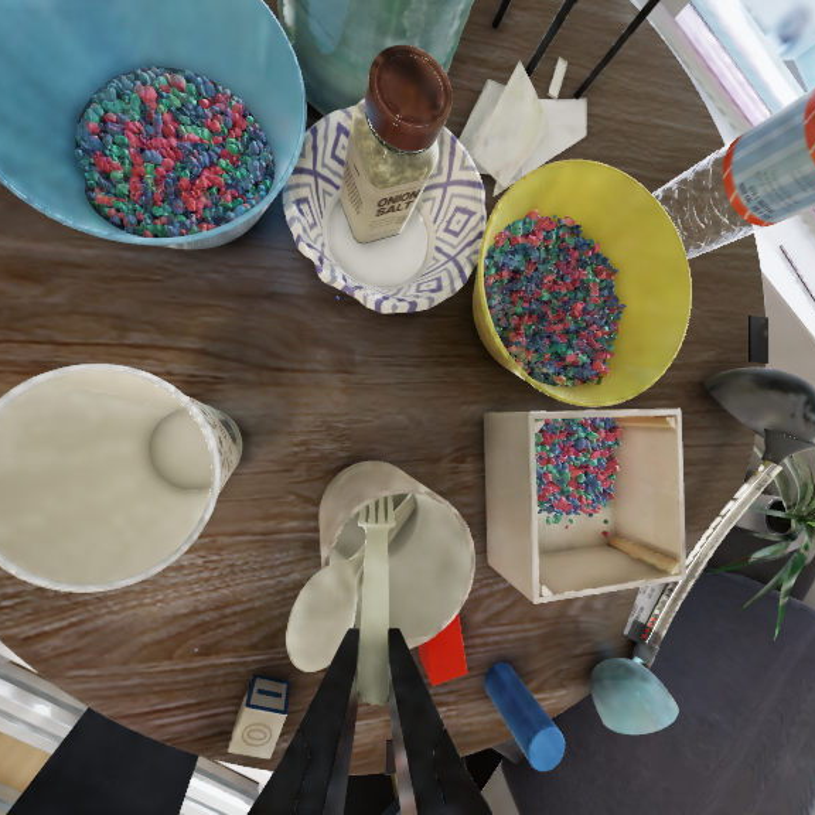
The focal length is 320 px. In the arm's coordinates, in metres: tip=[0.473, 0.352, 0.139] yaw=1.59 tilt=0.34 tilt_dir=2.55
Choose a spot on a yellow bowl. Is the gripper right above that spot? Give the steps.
Yellow bowl: pixel (577, 340)
Spot straight below the gripper: (352, 563)
Error right in the picture ≈ 0.196 m
Error up in the picture ≈ 0.140 m
Picture right, in the arm's axes = (cos(yaw), sin(yaw)) = (cos(1.59), sin(1.59)) = (-0.019, 1.000)
Picture up, in the arm's axes = (-sin(yaw), cos(yaw)) = (-1.000, -0.019)
Move = error right × picture right + error up × picture up = 0.196 × (-0.019, 1.000) + 0.140 × (-1.000, -0.019) = (-0.144, 0.193) m
Goal = tip + move = (0.473, 0.352) + (-0.144, 0.193) = (0.329, 0.545) m
Distance to move = √((-0.144)² + 0.193²) = 0.241 m
Lined up (within 0.02 m)? 0.241 ≥ 0.02, so no
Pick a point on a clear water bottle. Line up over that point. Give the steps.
Clear water bottle: pixel (781, 153)
Spot straight below the gripper: (352, 563)
Error right in the picture ≈ 0.244 m
Error up in the picture ≈ 0.228 m
Picture right, in the arm's axes = (cos(yaw), sin(yaw)) = (cos(1.59), sin(1.59)) = (-0.019, 1.000)
Picture up, in the arm's axes = (-sin(yaw), cos(yaw)) = (-1.000, -0.019)
Move = error right × picture right + error up × picture up = 0.244 × (-0.019, 1.000) + 0.228 × (-1.000, -0.019) = (-0.233, 0.240) m
Goal = tip + move = (0.473, 0.352) + (-0.233, 0.240) = (0.240, 0.592) m
Distance to move = √((-0.233)² + 0.240²) = 0.334 m
Lined up already (within 0.02 m)? 0.334 ≥ 0.02, so no
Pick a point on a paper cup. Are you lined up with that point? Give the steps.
Paper cup: pixel (79, 515)
Spot straight below the gripper: (352, 563)
Error right in the picture ≈ -0.131 m
Error up in the picture ≈ 0.031 m
Picture right, in the arm's axes = (cos(yaw), sin(yaw)) = (cos(1.59), sin(1.59)) = (-0.019, 1.000)
Picture up, in the arm's axes = (-sin(yaw), cos(yaw)) = (-1.000, -0.019)
Move = error right × picture right + error up × picture up = -0.131 × (-0.019, 1.000) + 0.031 × (-1.000, -0.019) = (-0.029, -0.132) m
Goal = tip + move = (0.473, 0.352) + (-0.029, -0.132) = (0.444, 0.220) m
Distance to move = √((-0.029)² + (-0.132)²) = 0.135 m
Lined up (within 0.02 m)? 0.135 ≥ 0.02, so no
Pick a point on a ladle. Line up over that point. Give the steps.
Ladle: pixel (757, 399)
Spot straight below the gripper: (352, 563)
Error right in the picture ≈ 0.352 m
Error up in the picture ≈ 0.090 m
Picture right, in the arm's axes = (cos(yaw), sin(yaw)) = (cos(1.59), sin(1.59)) = (-0.019, 1.000)
Picture up, in the arm's axes = (-sin(yaw), cos(yaw)) = (-1.000, -0.019)
Move = error right × picture right + error up × picture up = 0.352 × (-0.019, 1.000) + 0.090 × (-1.000, -0.019) = (-0.097, 0.350) m
Goal = tip + move = (0.473, 0.352) + (-0.097, 0.350) = (0.376, 0.702) m
Distance to move = √((-0.097)² + 0.350²) = 0.363 m
Lined up already (within 0.02 m)? 0.363 ≥ 0.02, so no
